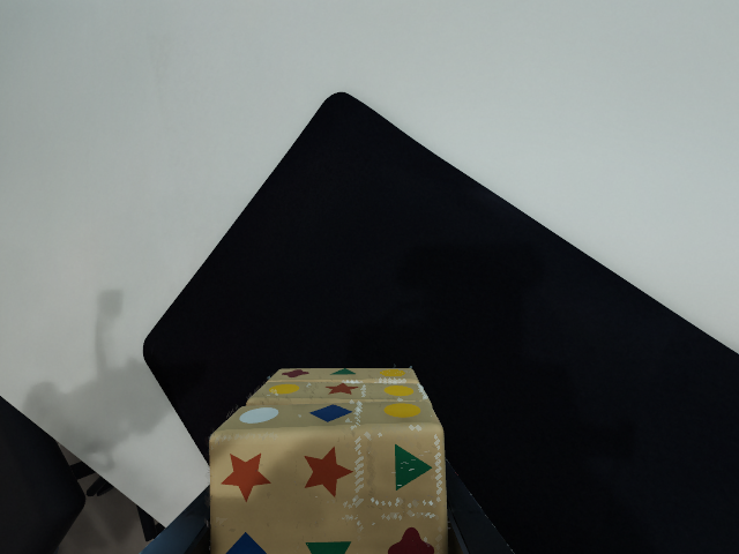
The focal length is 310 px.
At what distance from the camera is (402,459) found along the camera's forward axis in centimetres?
7.3

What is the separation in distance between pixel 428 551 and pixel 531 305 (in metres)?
0.14

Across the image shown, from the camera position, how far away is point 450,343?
0.619ft

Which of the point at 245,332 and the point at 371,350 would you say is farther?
the point at 245,332

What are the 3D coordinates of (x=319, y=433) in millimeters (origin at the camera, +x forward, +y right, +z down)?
(74, -12, 38)

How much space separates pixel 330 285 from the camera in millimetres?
221

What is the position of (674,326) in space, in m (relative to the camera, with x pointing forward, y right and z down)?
(0.154, 0.153, 0.025)

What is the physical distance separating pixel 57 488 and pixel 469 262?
1048 mm

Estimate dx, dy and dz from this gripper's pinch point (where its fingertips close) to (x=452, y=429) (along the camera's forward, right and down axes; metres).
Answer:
(0.079, 0.058, 0.029)

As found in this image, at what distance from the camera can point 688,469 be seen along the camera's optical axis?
0.478 feet

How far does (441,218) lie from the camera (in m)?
0.20

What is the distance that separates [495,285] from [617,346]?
0.07m

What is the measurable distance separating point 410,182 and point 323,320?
0.11 metres

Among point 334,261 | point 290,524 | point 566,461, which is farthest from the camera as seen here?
point 334,261

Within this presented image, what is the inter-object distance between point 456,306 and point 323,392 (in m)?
0.12

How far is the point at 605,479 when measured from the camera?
0.510ft

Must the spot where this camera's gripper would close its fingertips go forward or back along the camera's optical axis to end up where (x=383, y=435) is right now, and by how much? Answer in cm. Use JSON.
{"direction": "back", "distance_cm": 3.0}

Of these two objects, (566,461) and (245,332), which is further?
(245,332)

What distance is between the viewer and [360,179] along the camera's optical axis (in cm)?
22.3

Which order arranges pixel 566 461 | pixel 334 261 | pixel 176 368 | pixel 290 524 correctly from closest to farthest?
pixel 290 524 < pixel 566 461 < pixel 334 261 < pixel 176 368

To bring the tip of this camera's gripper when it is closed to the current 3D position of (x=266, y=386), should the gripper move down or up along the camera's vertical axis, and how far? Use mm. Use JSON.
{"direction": "up", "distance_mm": 25}

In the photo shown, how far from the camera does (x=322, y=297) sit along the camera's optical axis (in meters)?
0.22

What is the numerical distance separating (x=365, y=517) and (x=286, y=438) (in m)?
0.03

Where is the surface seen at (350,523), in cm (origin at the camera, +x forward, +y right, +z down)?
(7.3, -0.4, 5.8)

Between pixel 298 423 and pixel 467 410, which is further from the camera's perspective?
pixel 467 410

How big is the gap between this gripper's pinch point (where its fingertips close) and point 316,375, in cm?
3.0

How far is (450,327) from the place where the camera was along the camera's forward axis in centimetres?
19.0
